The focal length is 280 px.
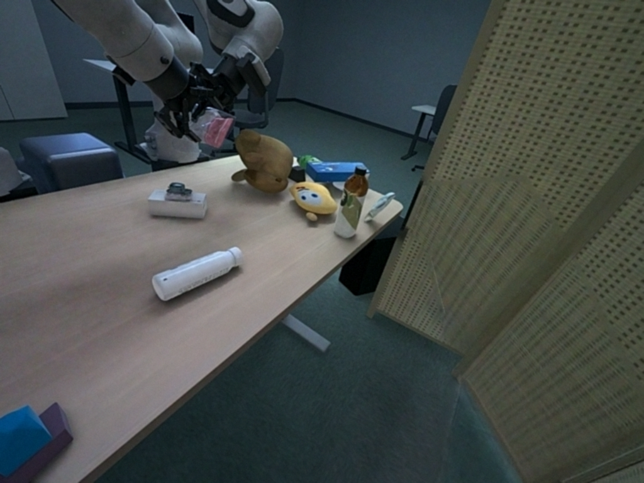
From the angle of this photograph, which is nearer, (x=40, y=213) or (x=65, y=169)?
(x=40, y=213)

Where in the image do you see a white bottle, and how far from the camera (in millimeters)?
[164, 288], 485 millimeters

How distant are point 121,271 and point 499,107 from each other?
112.0cm

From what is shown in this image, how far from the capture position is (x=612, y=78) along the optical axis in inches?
27.95

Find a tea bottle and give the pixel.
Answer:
(358, 186)

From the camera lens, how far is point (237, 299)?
1.788 feet

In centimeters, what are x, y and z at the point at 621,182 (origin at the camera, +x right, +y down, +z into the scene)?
(82.4, -16.2, 76.4)

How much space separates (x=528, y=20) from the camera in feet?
2.519

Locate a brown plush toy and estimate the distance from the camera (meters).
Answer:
(266, 163), 0.852 meters

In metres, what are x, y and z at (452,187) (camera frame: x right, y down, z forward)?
(0.491, -0.205, 1.045)

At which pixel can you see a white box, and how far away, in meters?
(177, 206), 0.718 meters

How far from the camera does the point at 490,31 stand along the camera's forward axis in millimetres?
821

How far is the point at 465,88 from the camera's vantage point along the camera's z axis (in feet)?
2.983

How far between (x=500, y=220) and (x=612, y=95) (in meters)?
0.421

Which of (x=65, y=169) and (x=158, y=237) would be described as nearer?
(x=158, y=237)

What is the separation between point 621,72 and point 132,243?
125.6 cm

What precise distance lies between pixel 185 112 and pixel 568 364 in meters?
1.245

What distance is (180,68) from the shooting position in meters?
0.497

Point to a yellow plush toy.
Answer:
[318, 194]

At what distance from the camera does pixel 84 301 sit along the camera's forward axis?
0.483 m

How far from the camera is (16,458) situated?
0.904 feet

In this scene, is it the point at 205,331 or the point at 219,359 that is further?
the point at 205,331
